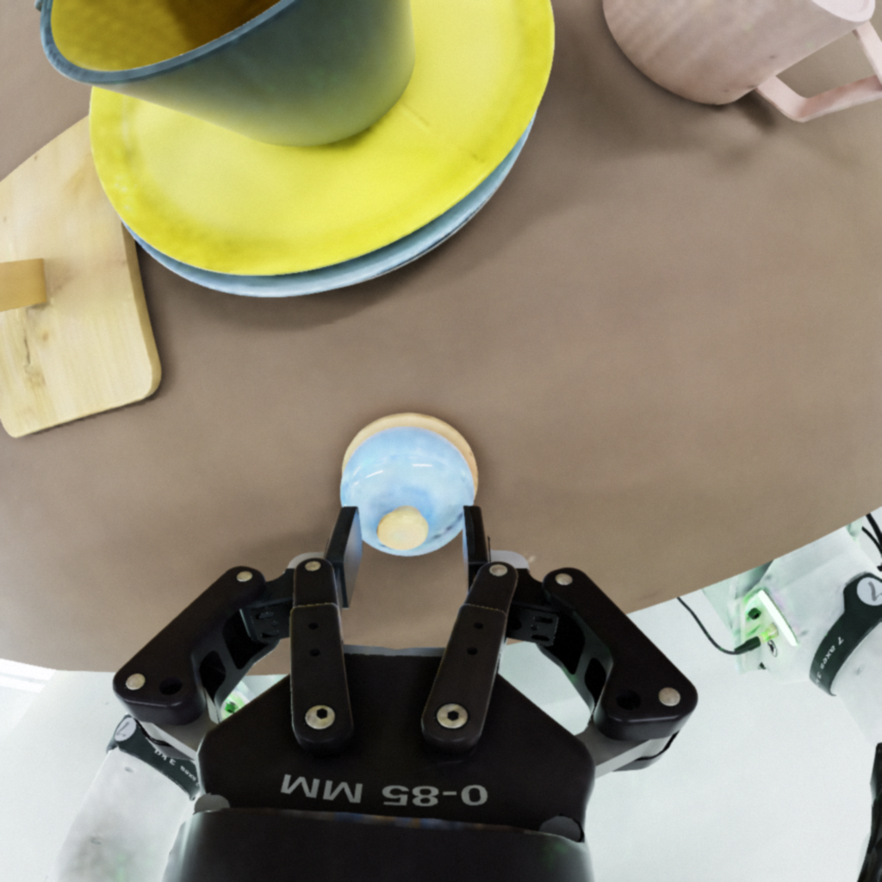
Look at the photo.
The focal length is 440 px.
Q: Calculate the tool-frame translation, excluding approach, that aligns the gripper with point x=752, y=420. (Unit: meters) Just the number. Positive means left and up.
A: [-0.180, 0.033]
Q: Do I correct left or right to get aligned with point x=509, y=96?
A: right
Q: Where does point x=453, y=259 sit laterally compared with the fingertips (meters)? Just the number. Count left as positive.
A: -0.016
